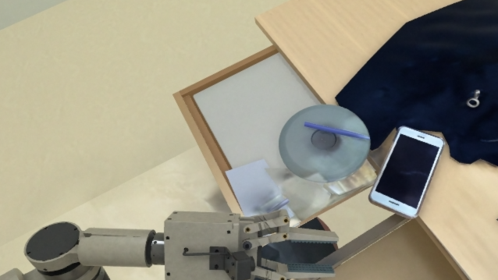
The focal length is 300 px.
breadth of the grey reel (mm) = 169
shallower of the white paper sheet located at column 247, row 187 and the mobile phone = mobile phone
